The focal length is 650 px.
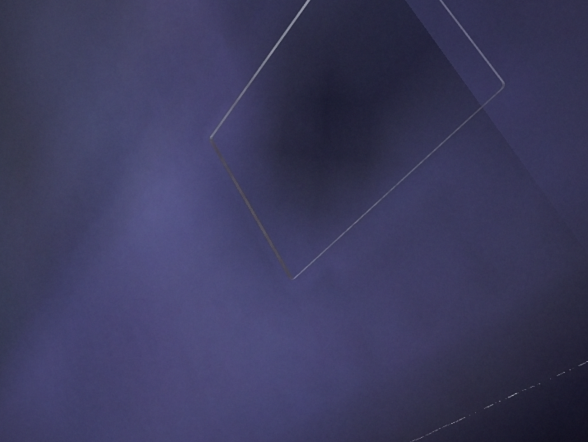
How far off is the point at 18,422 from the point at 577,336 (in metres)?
0.466

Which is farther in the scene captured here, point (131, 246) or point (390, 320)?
point (131, 246)

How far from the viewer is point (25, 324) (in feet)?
1.561

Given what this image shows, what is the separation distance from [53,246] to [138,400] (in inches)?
4.61

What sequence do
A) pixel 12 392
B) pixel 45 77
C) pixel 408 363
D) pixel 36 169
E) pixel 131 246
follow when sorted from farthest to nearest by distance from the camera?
pixel 12 392 > pixel 36 169 > pixel 45 77 > pixel 131 246 > pixel 408 363

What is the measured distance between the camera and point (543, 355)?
0.202 metres

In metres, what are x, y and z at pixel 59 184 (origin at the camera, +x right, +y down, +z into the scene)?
(-0.145, -0.023, 0.401)

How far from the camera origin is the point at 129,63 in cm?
32.6

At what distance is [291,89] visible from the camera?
25.4 cm

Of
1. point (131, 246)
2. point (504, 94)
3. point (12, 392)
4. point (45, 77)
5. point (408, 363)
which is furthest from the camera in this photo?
point (12, 392)

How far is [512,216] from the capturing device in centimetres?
20.1

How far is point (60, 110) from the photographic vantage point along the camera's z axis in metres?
0.384

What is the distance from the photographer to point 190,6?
0.940 feet

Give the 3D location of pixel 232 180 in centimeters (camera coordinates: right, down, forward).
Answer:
(-2.7, -1.8, 28.8)

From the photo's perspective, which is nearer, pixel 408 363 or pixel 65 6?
pixel 408 363

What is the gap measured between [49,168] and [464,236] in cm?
28.7

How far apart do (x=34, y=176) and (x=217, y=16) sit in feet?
0.687

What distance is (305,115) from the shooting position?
0.825ft

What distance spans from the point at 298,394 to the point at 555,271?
0.131 meters

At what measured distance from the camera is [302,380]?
28.0 cm

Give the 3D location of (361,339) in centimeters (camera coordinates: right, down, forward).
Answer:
(2.6, 4.6, 25.2)

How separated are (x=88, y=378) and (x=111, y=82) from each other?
195 mm
